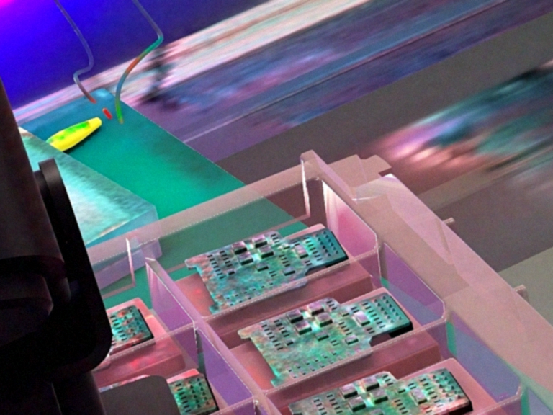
- the yellow tapered rod at pixel x=67, y=142 z distance from camera: 1.51 m
- depth to point x=248, y=299: 1.25 m
- point x=107, y=188 vs point x=471, y=393 closest: point x=471, y=393
- Distance (the yellow tapered rod at pixel x=67, y=142, point x=248, y=299): 0.29 m
